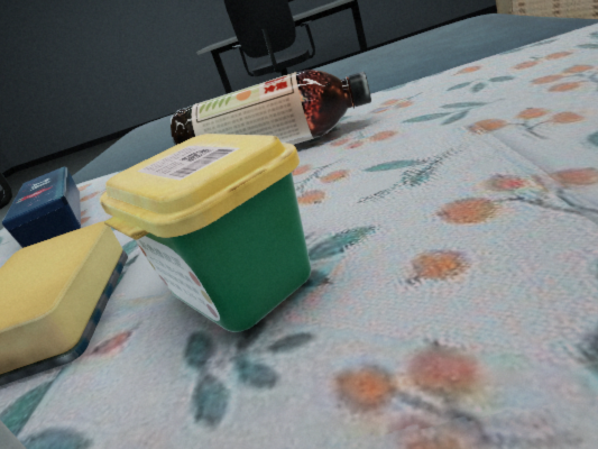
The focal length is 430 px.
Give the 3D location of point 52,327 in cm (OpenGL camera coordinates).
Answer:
(-12.0, -5.0, -20.4)

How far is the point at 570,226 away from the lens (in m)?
0.192

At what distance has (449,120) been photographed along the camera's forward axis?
356 mm

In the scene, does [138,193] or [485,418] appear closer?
[485,418]

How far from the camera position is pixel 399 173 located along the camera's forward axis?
294 millimetres

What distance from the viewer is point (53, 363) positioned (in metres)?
0.211

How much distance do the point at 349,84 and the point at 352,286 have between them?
0.252 m

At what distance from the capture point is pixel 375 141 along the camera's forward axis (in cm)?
36.5

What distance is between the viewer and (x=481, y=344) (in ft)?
0.494

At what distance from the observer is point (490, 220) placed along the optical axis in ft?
0.702

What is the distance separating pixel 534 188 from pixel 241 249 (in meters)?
0.159

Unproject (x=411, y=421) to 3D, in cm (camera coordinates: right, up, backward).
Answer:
(3.5, -6.1, -13.3)

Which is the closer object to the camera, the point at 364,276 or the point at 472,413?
the point at 472,413

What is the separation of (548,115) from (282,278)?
0.776 feet

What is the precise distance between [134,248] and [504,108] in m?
0.308

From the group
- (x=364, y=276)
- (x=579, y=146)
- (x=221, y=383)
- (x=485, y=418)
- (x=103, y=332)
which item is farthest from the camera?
(x=579, y=146)

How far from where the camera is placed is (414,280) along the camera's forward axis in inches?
7.53
